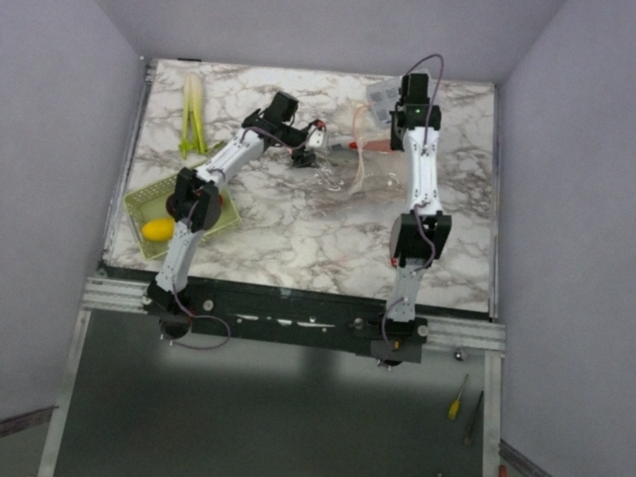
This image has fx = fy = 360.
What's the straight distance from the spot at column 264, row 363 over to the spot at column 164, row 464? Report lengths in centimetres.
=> 36.7 cm
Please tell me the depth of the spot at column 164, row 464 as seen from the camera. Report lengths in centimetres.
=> 96.7 cm
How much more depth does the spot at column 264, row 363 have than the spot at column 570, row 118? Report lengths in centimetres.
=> 21.9 cm
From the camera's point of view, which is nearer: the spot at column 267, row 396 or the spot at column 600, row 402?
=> the spot at column 600, row 402
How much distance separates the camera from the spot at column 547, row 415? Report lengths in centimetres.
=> 77.1 cm
